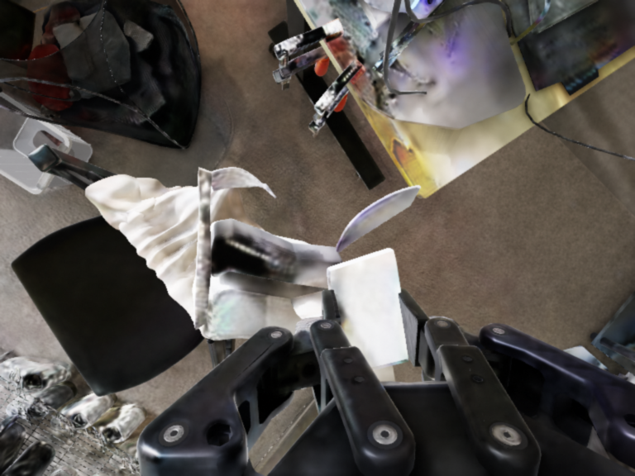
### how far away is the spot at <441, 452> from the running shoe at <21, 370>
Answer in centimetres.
About 177.1 centimeters

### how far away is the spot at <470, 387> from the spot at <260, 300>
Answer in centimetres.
About 18.8 centimeters

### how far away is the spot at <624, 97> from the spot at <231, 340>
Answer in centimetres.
About 176.7 centimeters

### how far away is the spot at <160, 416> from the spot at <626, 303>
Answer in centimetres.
About 194.8 centimeters

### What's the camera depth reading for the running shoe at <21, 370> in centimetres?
About 127.4 centimeters

